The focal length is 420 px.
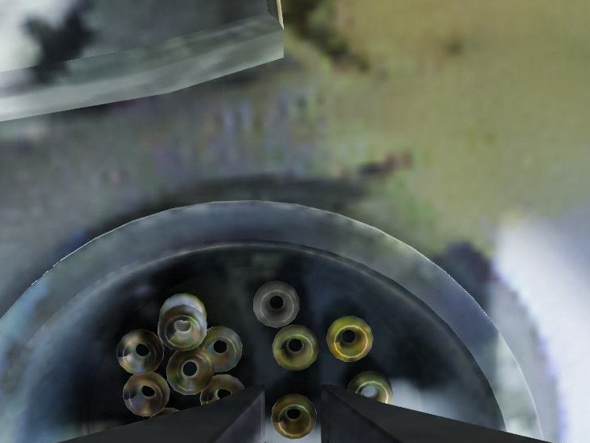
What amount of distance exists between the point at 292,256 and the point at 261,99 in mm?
39

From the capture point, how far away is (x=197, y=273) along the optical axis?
10.2 centimetres

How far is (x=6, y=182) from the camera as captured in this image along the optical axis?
0.077 metres

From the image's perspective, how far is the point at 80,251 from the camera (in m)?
0.076

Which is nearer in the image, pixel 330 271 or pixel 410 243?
pixel 410 243

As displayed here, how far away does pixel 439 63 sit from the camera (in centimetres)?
7.8

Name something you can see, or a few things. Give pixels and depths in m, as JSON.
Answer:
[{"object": "glossy ring", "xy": [295, 428], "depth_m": 0.103}]

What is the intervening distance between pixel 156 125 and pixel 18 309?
0.139ft

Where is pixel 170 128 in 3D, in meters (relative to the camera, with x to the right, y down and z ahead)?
(-0.023, -0.017, 0.077)

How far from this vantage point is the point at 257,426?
0.258 ft

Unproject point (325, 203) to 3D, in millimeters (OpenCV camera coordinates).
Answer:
(6, -3, 79)

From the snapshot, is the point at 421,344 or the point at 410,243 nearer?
the point at 410,243

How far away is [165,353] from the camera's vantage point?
0.104m

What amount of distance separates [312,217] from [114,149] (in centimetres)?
3.9

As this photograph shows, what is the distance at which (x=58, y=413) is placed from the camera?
0.324 ft

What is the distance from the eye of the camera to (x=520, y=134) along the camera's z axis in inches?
3.13

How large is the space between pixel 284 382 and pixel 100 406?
4.7cm
